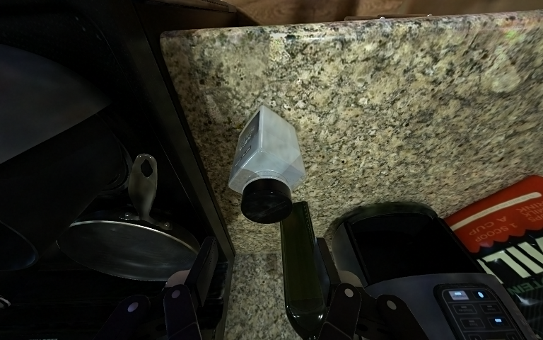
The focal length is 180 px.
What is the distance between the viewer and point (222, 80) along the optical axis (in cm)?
25.9

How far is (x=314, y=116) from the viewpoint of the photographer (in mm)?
297

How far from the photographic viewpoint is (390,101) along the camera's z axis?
283 millimetres

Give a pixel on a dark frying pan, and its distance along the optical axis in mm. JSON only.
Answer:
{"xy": [140, 243], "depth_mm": 427}

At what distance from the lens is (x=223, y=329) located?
1.489ft

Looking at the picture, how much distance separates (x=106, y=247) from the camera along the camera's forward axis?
1.429ft

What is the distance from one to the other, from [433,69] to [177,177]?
1.397 ft

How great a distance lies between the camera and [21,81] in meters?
0.152

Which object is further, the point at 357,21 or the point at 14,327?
the point at 14,327

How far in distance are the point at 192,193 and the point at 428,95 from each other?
0.423m

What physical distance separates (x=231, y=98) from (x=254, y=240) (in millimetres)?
433

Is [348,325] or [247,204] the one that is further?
[247,204]

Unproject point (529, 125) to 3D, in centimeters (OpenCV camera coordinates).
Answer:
(45.4, -7.8, 31.6)

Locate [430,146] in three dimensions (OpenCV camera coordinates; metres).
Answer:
(0.304, -0.044, 0.341)

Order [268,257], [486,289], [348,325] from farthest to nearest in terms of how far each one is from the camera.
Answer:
[268,257], [486,289], [348,325]

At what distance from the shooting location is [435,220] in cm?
45.5

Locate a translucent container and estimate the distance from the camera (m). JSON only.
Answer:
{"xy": [264, 135], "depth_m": 0.209}

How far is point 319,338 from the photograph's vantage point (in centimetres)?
7.2

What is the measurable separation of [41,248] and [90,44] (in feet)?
0.680
